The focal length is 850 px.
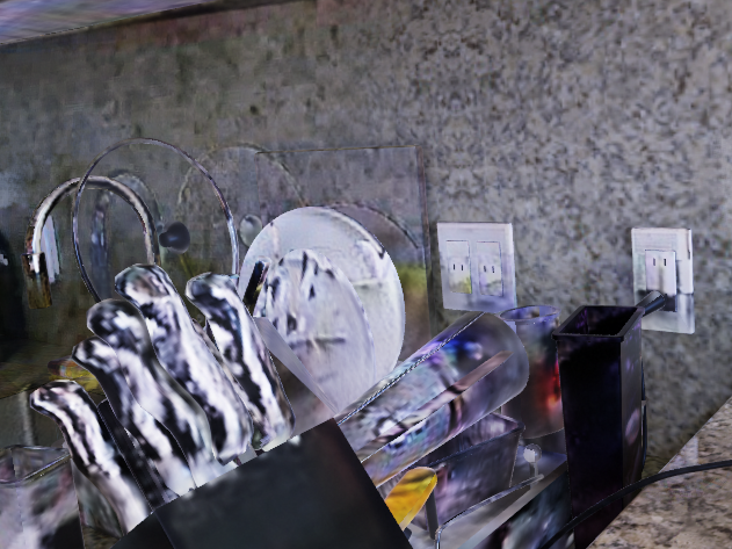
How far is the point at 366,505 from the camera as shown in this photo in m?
0.53

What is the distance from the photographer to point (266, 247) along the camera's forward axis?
104.8cm

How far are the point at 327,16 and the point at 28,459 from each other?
2.132 ft

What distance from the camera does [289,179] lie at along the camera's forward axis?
1.21m

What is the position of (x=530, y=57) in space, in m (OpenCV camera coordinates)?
(0.186, -0.246, 0.939)

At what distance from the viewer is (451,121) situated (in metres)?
1.03

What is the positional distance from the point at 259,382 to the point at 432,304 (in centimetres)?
56.1

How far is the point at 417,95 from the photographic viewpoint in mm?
1054

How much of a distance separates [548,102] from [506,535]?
0.49m

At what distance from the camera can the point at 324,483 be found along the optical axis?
0.52 metres

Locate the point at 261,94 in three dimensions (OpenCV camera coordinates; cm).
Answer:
(-14.9, -25.9, 123.5)

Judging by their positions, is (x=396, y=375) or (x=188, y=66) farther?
(x=188, y=66)

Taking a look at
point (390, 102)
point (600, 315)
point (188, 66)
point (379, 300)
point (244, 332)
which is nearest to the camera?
point (244, 332)

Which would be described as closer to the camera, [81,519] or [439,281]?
[81,519]

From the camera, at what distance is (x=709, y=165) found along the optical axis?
0.83 m

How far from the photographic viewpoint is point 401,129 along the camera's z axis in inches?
42.55

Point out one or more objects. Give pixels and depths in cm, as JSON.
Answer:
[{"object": "kitchen knife", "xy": [179, 332], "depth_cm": 51.9}, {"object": "black utensil holder", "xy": [608, 450], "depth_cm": 68.5}]

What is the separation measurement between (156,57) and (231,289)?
937mm
